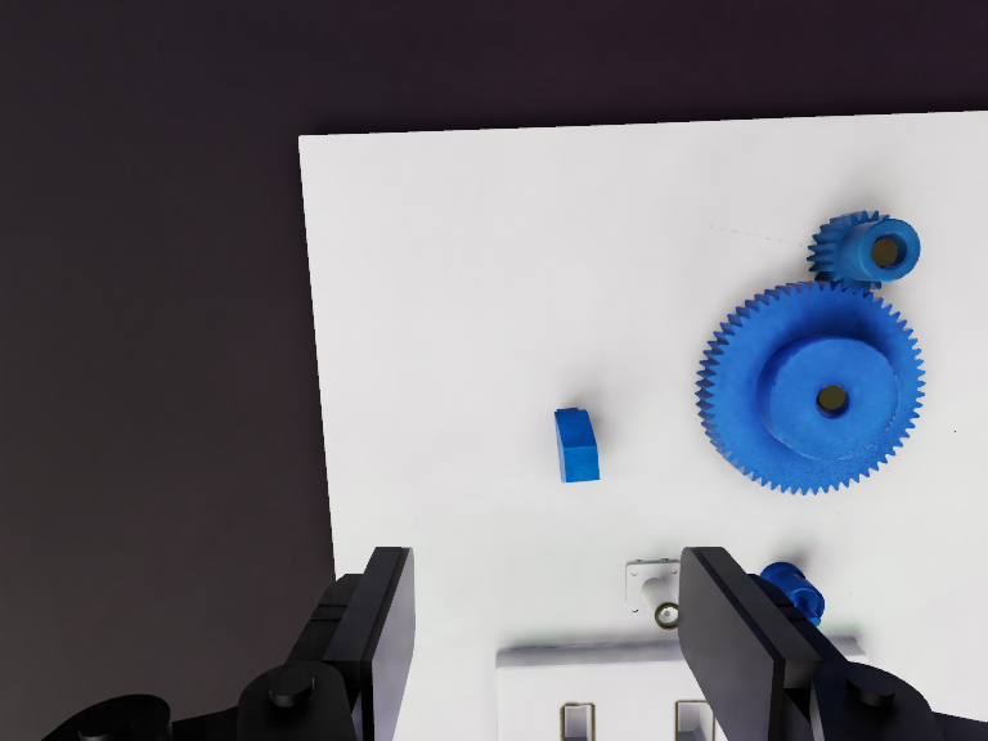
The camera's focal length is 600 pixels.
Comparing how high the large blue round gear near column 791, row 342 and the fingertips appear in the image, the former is higher.
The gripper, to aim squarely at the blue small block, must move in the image up.
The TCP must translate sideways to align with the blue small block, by 10 mm to the right.
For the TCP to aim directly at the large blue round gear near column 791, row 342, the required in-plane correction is 72 mm to the right and 43 mm up.
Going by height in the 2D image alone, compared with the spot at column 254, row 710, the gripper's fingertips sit higher.
